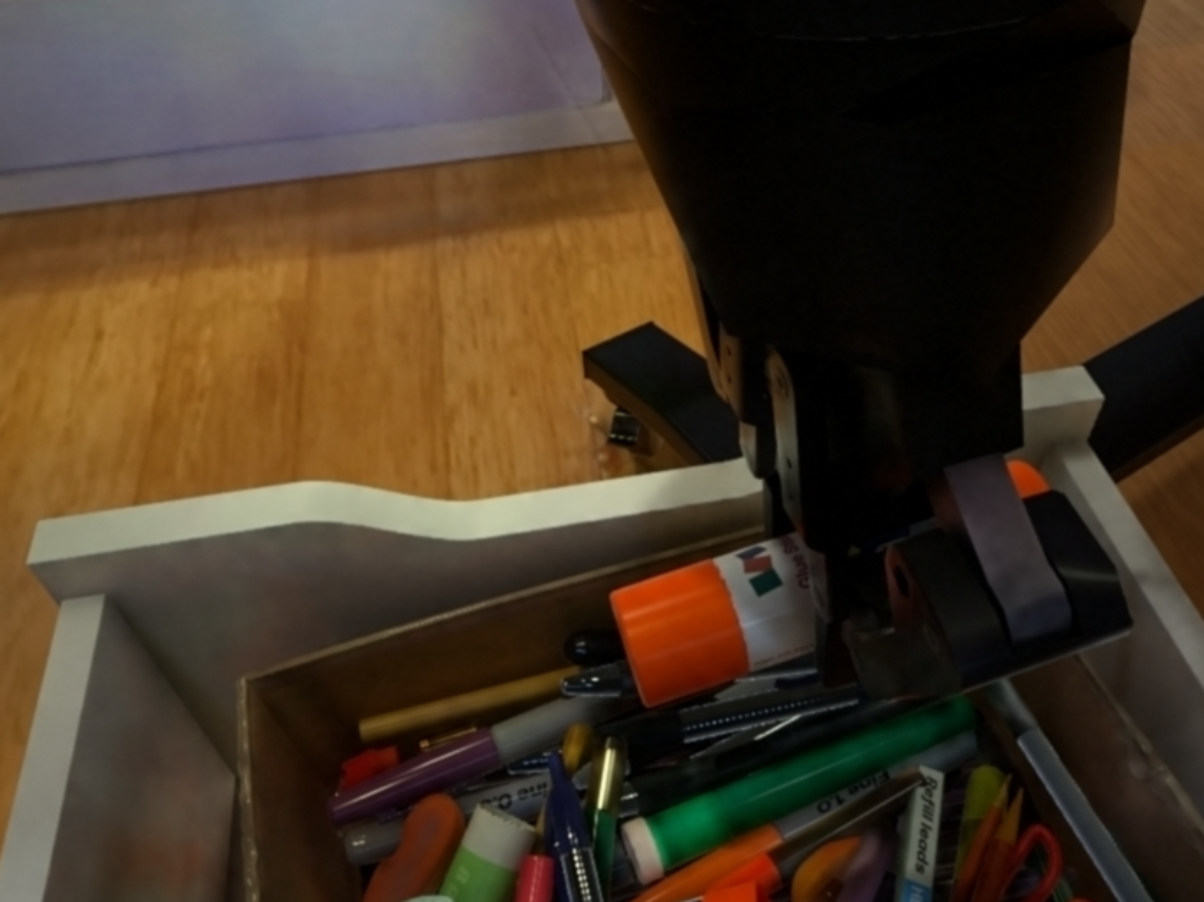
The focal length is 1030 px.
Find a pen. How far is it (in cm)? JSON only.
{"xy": [1128, 885], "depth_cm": 27.9}
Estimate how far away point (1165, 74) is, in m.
1.463
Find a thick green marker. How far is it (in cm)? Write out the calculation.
Location: (847, 765)
Edges: (612, 858), (975, 724)
Size in pixels = sqrt((975 - 612)**2 + (858 - 724)**2) = 387 px
True size ~ 13.0 cm
Distance = focal length * true size / size in pixels = 1030 * 13.0 / 387 = 34.6 cm
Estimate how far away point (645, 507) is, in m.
0.325
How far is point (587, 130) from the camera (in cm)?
132.0
